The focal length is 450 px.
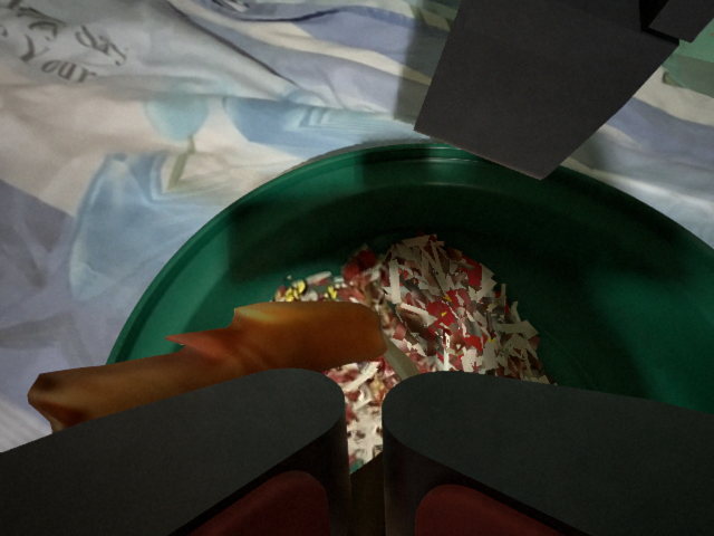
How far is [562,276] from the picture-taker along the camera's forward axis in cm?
31.4

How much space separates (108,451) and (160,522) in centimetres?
1.9

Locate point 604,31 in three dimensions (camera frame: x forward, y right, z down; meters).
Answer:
(0.080, 0.043, -0.041)

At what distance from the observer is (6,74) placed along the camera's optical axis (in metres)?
0.46

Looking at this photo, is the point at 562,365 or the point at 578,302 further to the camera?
the point at 578,302

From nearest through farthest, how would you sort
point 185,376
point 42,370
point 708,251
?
point 185,376
point 708,251
point 42,370

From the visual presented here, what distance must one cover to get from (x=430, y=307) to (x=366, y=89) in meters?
0.22

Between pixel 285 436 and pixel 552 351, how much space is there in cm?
25.5

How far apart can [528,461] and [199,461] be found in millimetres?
47

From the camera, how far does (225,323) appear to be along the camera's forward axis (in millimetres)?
296

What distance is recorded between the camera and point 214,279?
27.4 cm

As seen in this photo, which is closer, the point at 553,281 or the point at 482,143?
the point at 482,143

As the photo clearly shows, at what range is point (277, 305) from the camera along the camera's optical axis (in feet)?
0.45

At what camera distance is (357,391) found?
267 millimetres

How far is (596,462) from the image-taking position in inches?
2.46

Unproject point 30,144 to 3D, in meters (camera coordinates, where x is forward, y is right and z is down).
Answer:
(0.408, -0.294, -0.111)

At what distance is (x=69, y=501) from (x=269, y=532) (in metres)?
0.03

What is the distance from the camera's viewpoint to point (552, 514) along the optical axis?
5.5cm

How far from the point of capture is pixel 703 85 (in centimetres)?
41.4

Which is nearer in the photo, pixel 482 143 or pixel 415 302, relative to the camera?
pixel 482 143

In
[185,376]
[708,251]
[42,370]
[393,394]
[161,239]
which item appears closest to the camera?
[393,394]

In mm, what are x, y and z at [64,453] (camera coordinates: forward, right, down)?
(70, -45, 29)

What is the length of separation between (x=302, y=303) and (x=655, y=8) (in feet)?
0.34
